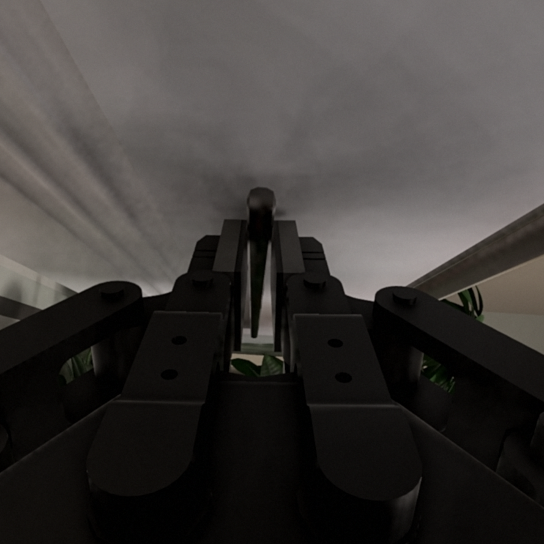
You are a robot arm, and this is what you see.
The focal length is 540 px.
Camera-to-surface at (x=248, y=181) range? Report lengths in inches. Number only.
Answer:
5.2
Camera-to-surface at (x=210, y=212) range? Report lengths in inches. Number only.
Answer:
6.3
Camera-to-surface at (x=421, y=380) range? Report lengths in inches. Number only.
Answer:
4.7
Camera-to-surface at (x=62, y=500) range? Report lengths in inches. Number only.
Answer:
2.6
Camera-to-surface at (x=360, y=385) range? Report lengths in inches. Number only.
Answer:
3.1
Camera-to-surface at (x=348, y=468) range? Report lengths in inches. Number only.
Answer:
2.4
Estimate how far from the lens the surface at (x=147, y=202) is. Report lengths in inches. Number only.
Answer:
6.2
